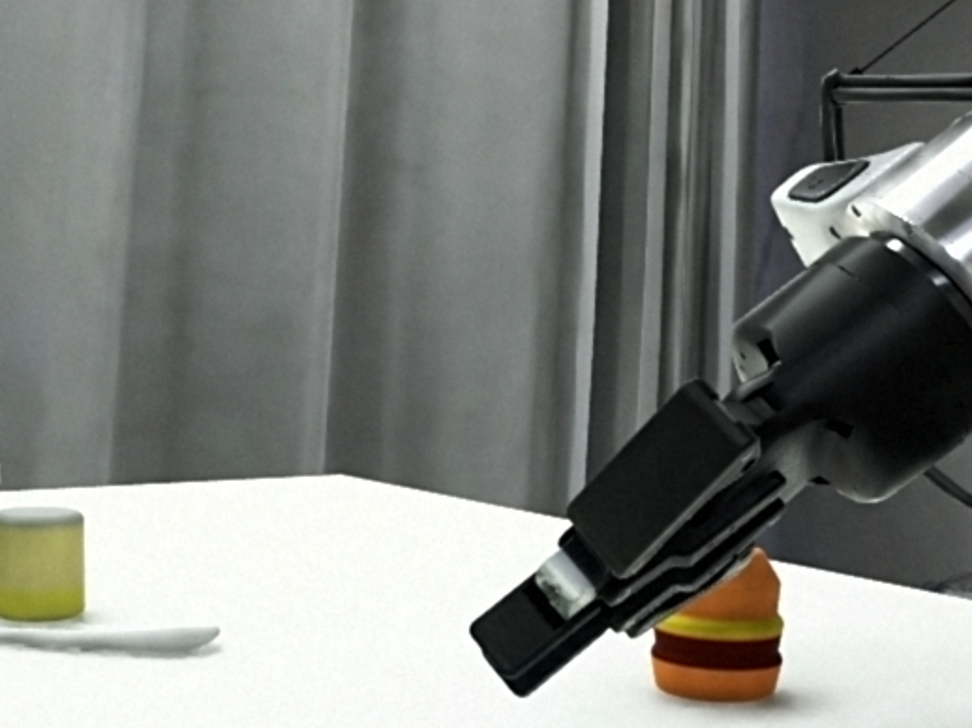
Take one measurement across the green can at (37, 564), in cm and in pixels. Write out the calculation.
Real size ≈ 5.7 cm
Edge pixels: (37, 507), (37, 622)
Size in pixels = 622 - 507 = 115 px
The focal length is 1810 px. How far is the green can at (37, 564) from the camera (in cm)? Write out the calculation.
Distance from the camera = focal length × real size / size in pixels = 1810 × 5.7 / 115 = 89.7 cm
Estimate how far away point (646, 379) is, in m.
2.473
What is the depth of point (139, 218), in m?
2.209
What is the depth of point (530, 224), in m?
2.409
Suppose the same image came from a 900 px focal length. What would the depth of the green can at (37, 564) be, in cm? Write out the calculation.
Distance from the camera = focal length × real size / size in pixels = 900 × 5.7 / 115 = 44.6 cm
